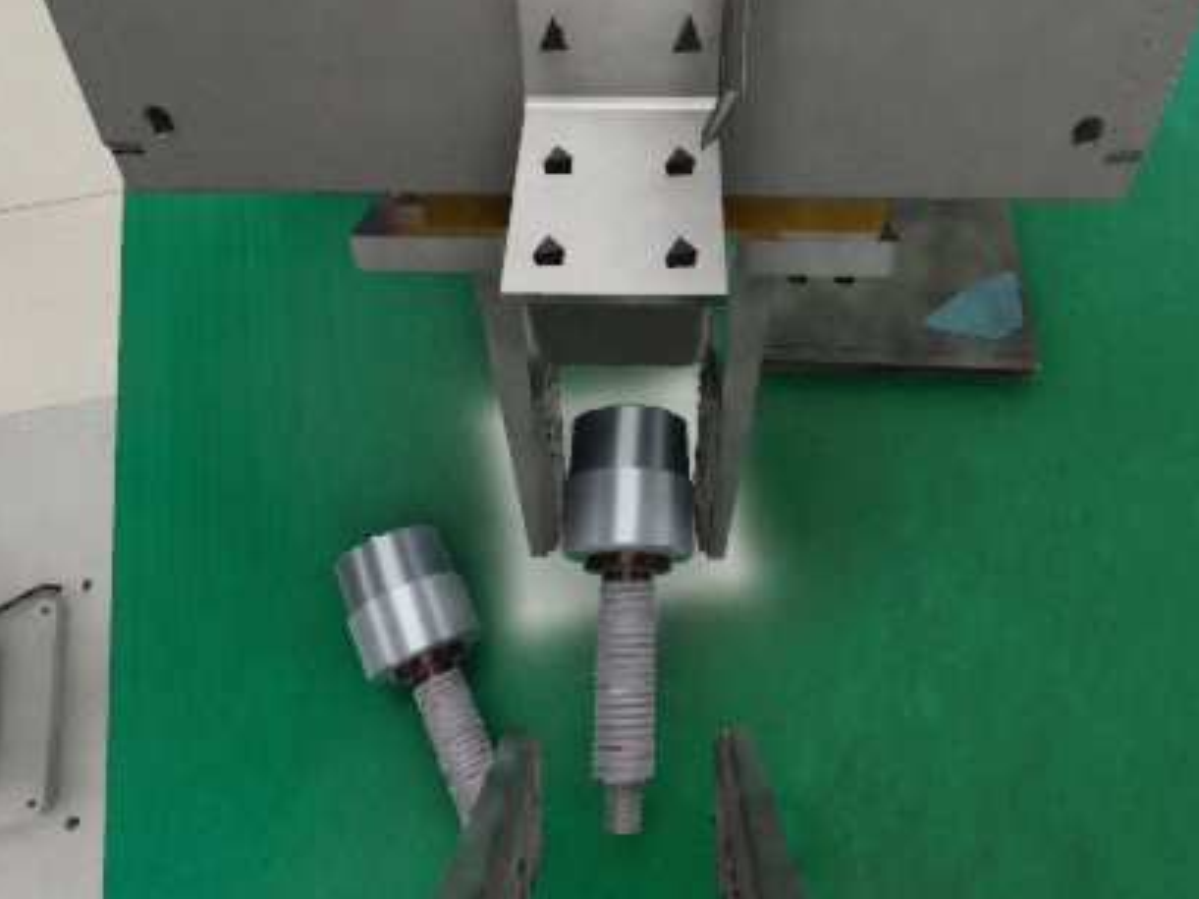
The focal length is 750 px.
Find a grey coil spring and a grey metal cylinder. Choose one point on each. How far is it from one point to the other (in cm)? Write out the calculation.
Grey coil spring: at (623, 623), depth ≈ 16.8 cm
Grey metal cylinder: at (402, 638), depth ≈ 19.3 cm
Gap in the image plane ≈ 5.9 cm
Depth gap = 19.3 - 16.8 = 2.5 cm
Distance = sqrt(gap in the image plane^2 + depth gap^2) = sqrt(5.9^2 + 2.5^2) = 6.4 cm
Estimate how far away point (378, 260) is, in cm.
12.6
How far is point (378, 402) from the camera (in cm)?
24.9
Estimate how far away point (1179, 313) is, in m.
0.261
